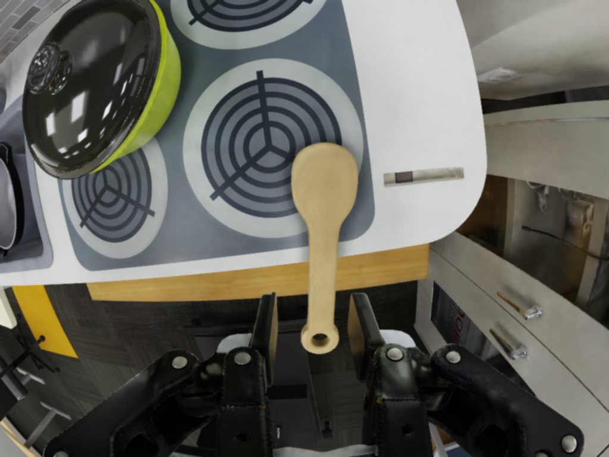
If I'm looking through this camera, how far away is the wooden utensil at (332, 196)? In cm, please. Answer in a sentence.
The camera is 16 cm from the wooden utensil at (332, 196).

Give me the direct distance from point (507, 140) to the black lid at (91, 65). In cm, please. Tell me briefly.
64 cm

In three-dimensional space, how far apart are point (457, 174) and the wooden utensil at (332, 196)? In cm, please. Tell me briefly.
Estimated: 10 cm.

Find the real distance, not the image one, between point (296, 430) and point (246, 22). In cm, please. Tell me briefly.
Roughly 147 cm.

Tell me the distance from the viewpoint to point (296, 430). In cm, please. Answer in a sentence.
Point (296, 430) sits about 107 cm away.

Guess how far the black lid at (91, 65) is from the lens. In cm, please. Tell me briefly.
Around 8 cm.

